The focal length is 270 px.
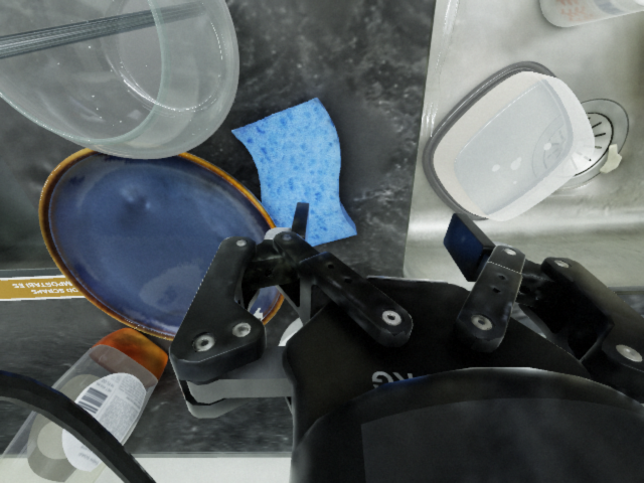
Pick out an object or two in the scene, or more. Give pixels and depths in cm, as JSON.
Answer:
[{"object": "scrap", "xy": [611, 165], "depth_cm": 37.5}, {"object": "food tub", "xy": [508, 152], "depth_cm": 31.0}]

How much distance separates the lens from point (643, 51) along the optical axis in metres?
0.312

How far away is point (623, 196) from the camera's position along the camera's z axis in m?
0.394

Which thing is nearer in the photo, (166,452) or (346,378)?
(346,378)

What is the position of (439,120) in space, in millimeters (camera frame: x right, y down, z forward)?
(152, -157, 349)

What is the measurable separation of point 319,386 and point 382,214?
0.693 feet

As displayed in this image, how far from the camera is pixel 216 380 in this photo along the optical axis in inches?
2.75

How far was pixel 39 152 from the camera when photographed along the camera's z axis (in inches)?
9.22

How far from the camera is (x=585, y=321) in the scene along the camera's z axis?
94 mm

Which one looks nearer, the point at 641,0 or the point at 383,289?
the point at 383,289

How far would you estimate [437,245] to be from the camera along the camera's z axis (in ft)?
1.310

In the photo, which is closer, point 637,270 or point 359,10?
point 359,10

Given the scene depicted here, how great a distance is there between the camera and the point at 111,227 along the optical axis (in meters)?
0.257

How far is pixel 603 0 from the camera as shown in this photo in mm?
233

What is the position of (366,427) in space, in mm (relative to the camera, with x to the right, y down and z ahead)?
(7, 28, 41)

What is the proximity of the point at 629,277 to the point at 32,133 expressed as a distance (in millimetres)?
629

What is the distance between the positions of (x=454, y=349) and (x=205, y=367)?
6.6 cm

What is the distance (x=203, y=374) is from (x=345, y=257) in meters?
0.223
